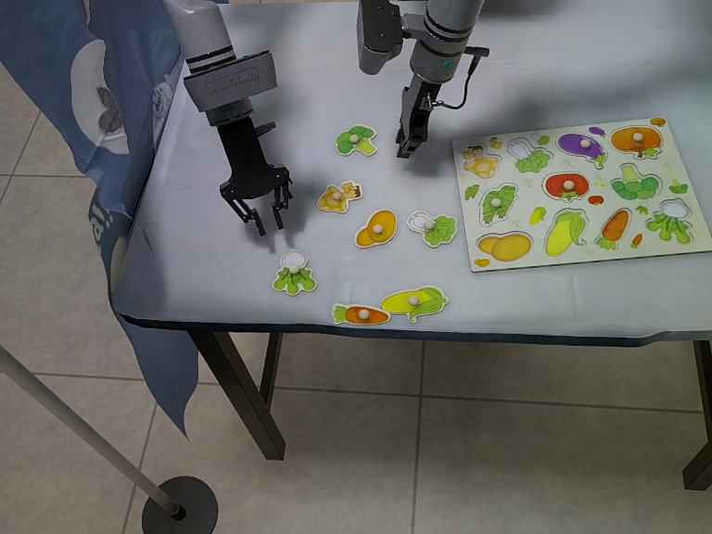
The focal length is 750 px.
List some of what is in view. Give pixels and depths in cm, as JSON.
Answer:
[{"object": "vegetable puzzle board", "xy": [634, 225], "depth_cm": 95.0}]

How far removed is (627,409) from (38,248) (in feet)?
4.97

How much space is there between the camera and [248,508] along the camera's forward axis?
1556 millimetres

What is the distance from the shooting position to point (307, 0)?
2.42 m

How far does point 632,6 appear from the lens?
1.18m

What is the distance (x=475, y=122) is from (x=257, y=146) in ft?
1.13

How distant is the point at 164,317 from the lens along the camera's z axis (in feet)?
3.12

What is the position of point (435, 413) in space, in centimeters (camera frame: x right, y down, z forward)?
(17.3, 31.9, 162.9)

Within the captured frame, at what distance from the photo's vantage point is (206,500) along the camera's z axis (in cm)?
156.2

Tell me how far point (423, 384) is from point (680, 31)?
0.89 meters

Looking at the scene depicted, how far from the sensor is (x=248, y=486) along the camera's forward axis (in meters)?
1.58

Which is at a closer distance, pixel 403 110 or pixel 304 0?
pixel 403 110

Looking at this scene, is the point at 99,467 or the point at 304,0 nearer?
the point at 99,467

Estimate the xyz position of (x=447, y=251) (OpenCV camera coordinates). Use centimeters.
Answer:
(11.8, -2.0, 96.3)

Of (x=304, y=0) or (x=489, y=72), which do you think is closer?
(x=489, y=72)

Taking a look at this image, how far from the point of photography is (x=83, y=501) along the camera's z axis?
1598 mm

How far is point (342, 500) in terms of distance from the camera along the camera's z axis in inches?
60.88

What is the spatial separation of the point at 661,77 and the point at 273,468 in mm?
1072
